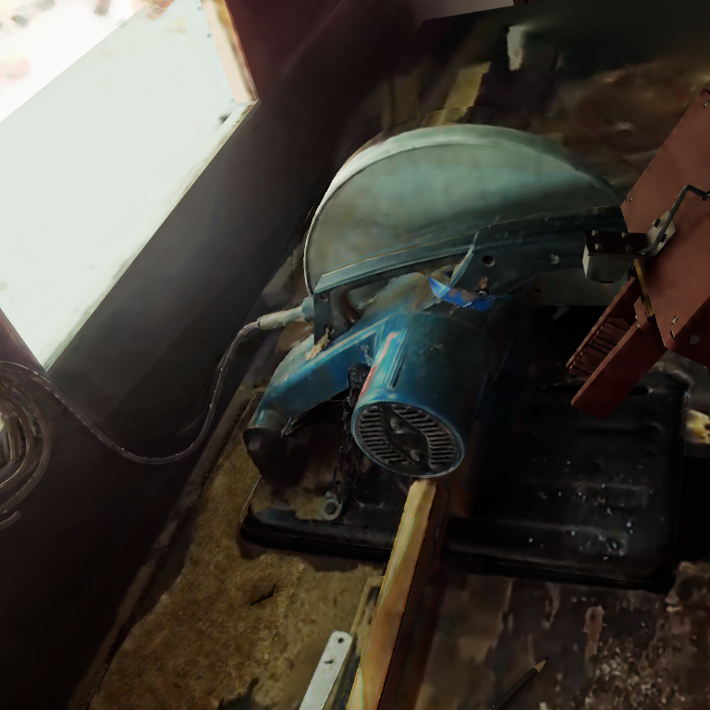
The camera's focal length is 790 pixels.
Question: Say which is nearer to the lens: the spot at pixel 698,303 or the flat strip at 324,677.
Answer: spot at pixel 698,303

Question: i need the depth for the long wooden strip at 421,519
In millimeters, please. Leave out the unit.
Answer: 760

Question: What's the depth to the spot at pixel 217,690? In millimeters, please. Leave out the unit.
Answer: 736

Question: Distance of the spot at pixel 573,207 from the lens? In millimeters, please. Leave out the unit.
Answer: 701

